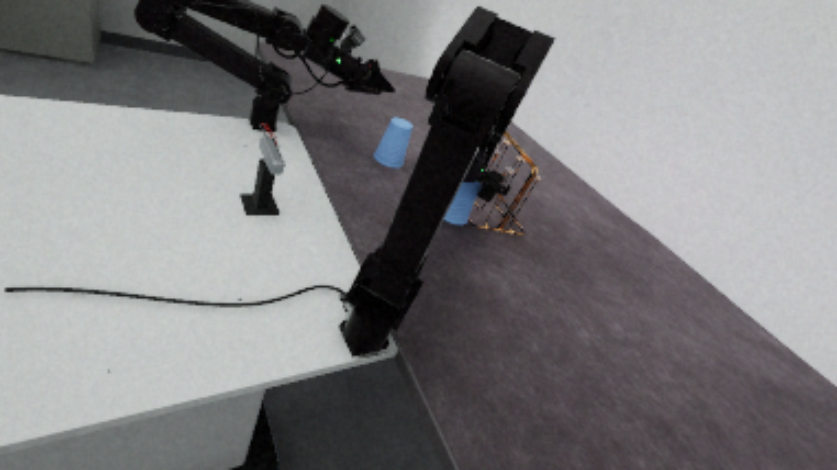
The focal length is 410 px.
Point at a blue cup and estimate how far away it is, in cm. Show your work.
Location: (400, 137)
Opposite edges: (385, 166), (407, 121)
Apparent size = √((407 − 385)² + (166 − 121)²) = 50 px
True size ≈ 12.3 cm
Depth = focal length × true size / apparent size = 410 × 12.3 / 50 = 100.9 cm
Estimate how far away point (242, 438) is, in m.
0.857
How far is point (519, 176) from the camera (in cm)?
124.8
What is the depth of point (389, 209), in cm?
86.7
